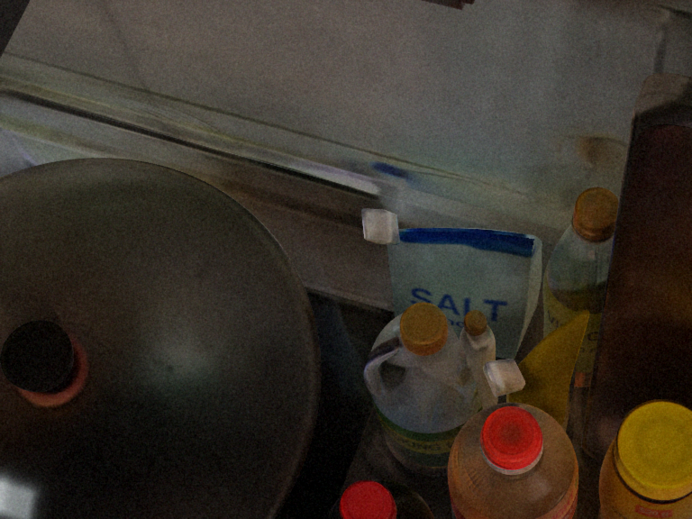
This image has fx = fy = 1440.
[request] Give the depth of the point at [449, 473] relative to the camera. In inches, please. Just the number.
[reply] 33.3
[request] How much distance separates the camera from the point at [464, 242] (inches)? Just the number.
[reply] 37.4
[request] Is the point at [293, 312] less than 21 inches away from where the picture was taken? Answer yes or no.
[reply] no
[request] How far apart, point to point, are the point at [428, 404] and the point at [449, 473] (inches)? Just the number.
[reply] 2.8
[request] For this image, determine the depth of the point at [416, 417]. In inches, please. Just the number.
[reply] 36.2
